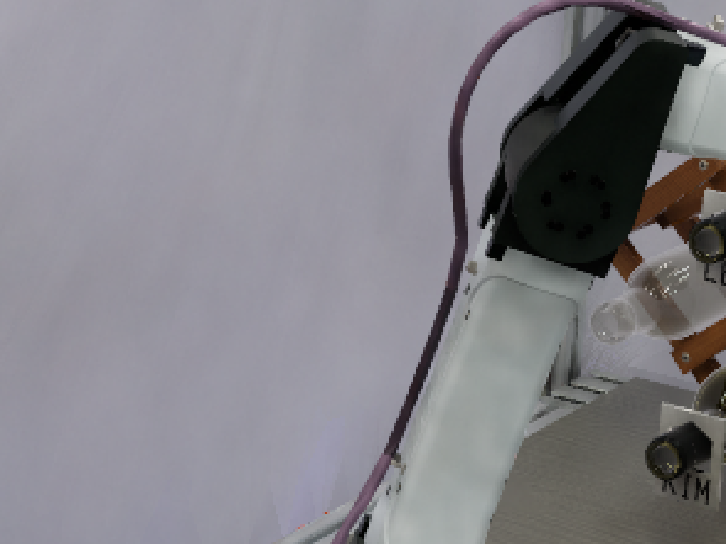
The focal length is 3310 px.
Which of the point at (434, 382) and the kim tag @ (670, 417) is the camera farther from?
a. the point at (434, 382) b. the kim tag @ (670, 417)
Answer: b
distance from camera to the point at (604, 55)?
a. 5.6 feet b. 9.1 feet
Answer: a
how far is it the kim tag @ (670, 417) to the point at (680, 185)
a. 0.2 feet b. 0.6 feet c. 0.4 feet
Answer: b
